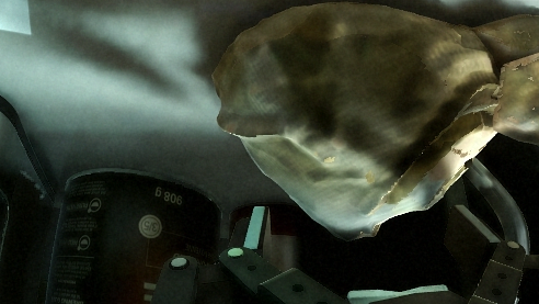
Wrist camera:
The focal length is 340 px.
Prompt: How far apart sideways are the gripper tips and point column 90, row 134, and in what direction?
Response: 0.165 meters to the left

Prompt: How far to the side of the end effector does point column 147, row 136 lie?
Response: 0.125 meters to the left

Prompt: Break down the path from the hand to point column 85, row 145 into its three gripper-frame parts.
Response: 0.177 meters to the left, 0.024 meters up, 0.051 meters forward

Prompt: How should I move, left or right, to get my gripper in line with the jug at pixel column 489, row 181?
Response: right

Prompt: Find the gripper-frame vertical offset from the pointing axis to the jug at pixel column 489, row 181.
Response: 0.018 meters down

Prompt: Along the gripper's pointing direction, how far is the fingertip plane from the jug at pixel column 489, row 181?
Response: about 0.087 meters

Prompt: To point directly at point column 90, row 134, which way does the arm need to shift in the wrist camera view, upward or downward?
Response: up

